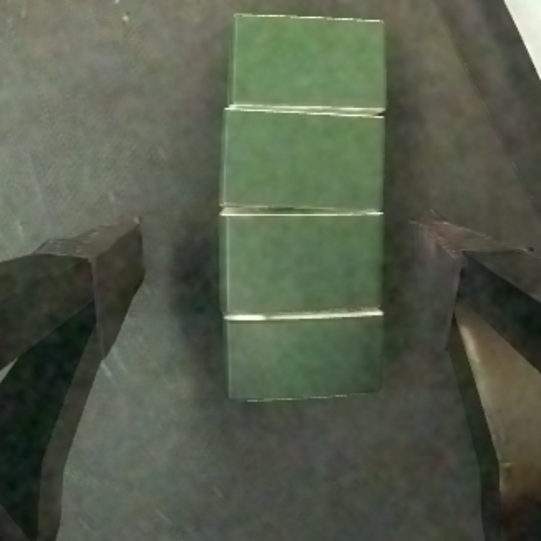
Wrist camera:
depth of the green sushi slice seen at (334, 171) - 10.9 centimeters
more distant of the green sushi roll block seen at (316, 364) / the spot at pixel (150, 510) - The spot at pixel (150, 510)
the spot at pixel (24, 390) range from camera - 9.1 centimeters
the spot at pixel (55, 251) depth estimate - 9.9 centimeters
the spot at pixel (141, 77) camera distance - 13.8 centimeters
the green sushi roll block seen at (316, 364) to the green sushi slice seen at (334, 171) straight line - 4.4 centimeters
